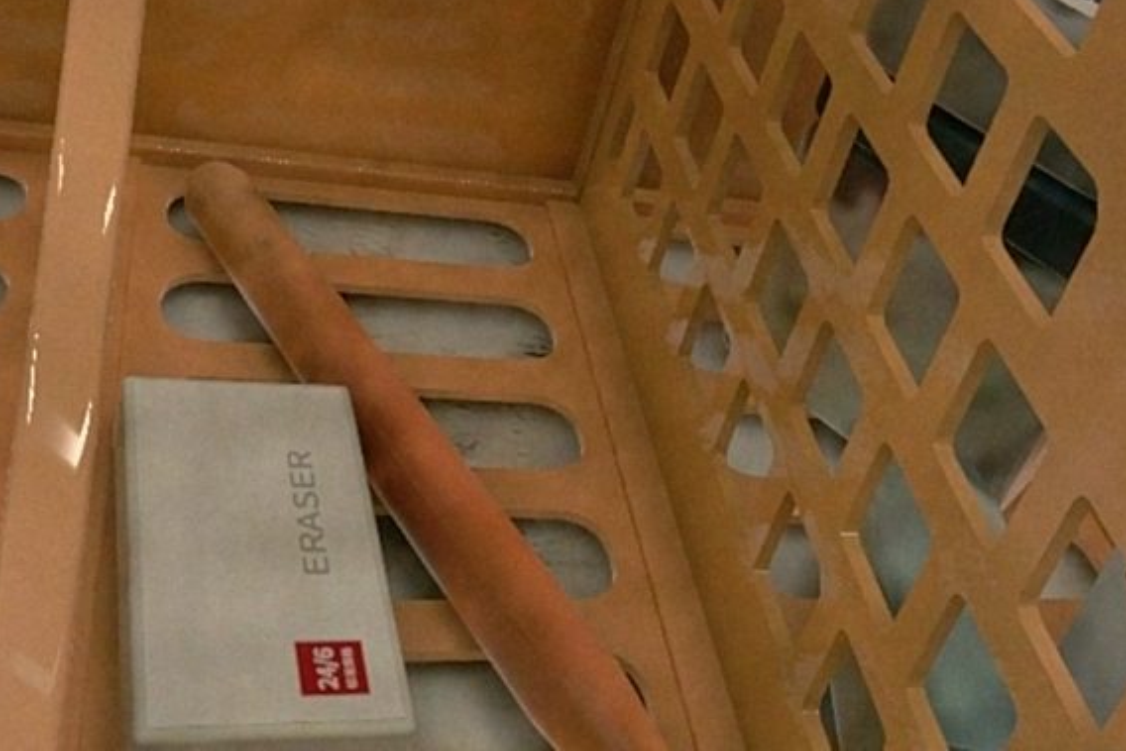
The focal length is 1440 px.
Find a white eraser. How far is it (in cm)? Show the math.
Location: (260, 603)
Edge pixels: (117, 567), (382, 561)
Size in pixels = √((382 − 117)² + (567 − 561)²) = 265 px
True size ≈ 2.9 cm
Depth = focal length × true size / size in pixels = 1440 × 2.9 / 265 = 15.8 cm
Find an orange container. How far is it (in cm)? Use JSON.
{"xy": [238, 38], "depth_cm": 23.4}
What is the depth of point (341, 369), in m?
0.198
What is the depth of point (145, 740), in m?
0.142
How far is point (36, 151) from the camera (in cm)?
23.3
